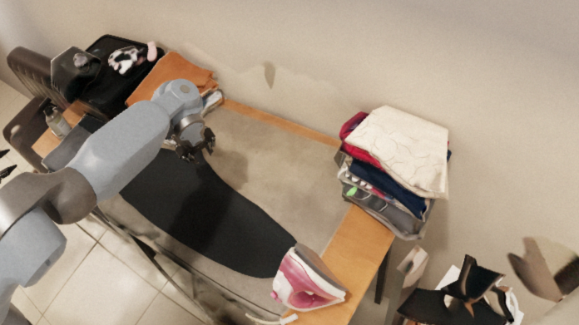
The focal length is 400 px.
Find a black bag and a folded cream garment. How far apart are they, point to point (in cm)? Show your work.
Black bag: at (76, 84), depth ≈ 98.0 cm
Folded cream garment: at (423, 141), depth ≈ 75.8 cm
Gap in the image plane ≈ 93.0 cm
Depth gap = 98.0 − 75.8 = 22.2 cm
Distance = √(gap in the image plane² + depth gap²) = √(93.0² + 22.2²) = 95.6 cm
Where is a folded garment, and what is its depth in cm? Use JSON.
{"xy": [404, 228], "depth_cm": 80.7}
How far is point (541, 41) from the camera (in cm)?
52.8
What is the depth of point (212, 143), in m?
0.881
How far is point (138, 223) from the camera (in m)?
0.914
